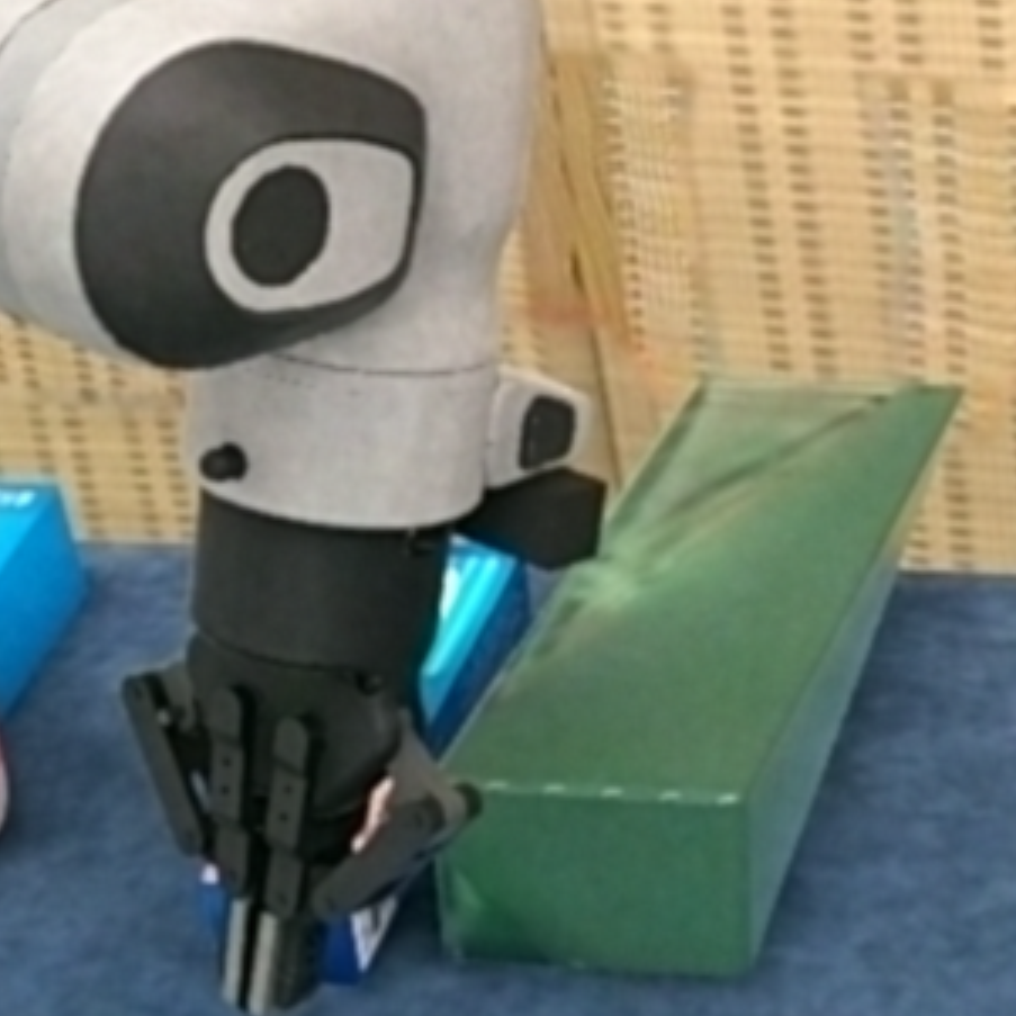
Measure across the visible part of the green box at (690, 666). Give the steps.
Actual span ≈ 11.6 cm
Endpoints: (540, 611), (840, 722)
Span in the image = √((840 − 540)² + (722 − 611)²) = 320 px
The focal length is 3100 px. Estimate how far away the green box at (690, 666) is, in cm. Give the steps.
Distance = focal length × actual span ÷ span in the image = 3100 × 11.6 ÷ 320 = 112.4 cm
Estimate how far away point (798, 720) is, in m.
1.082
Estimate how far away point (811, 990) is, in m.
1.075
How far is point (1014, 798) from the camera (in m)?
1.157
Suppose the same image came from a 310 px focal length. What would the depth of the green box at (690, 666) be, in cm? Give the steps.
Distance = focal length × actual span ÷ span in the image = 310 × 11.6 ÷ 320 = 11.2 cm
